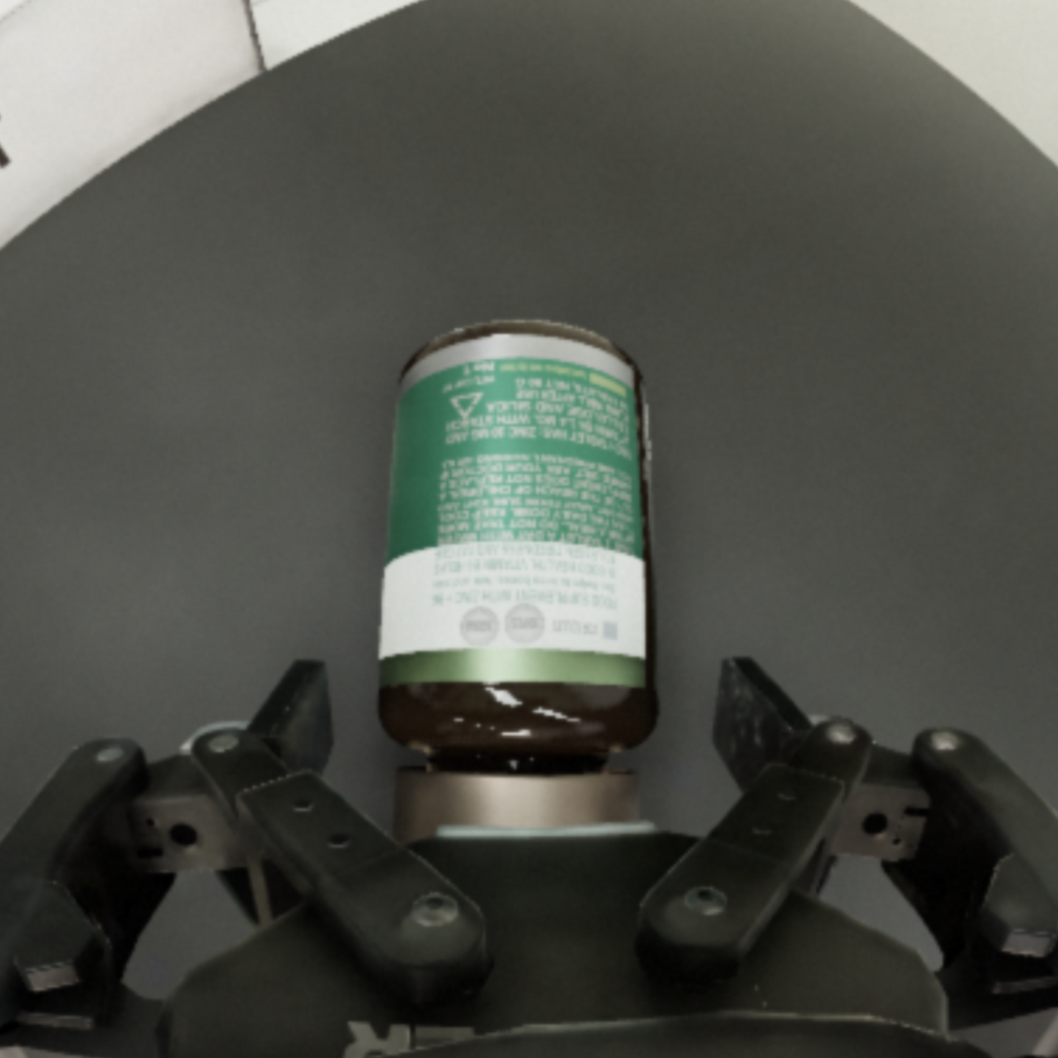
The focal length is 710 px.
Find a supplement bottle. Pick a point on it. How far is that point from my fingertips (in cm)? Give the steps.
Where the fingertips would meet: pixel (522, 676), depth ≈ 16.3 cm
Supplement bottle: pixel (506, 408), depth ≈ 14.3 cm
Forward = object depth - fingertip depth = 14.3 - 16.3 = -2.0 cm
Right of the fingertips ≈ -0.4 cm
Down from the fingertips ≈ -5.8 cm
Total distance = sqrt(forward^2 + right^2 + down^2) = sqrt((-2.0)^2 + (-0.4)^2 + (-5.8)^2) = 6.1 cm
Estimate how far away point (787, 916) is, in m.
0.068
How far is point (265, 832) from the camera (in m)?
0.077
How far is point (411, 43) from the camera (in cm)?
26.3
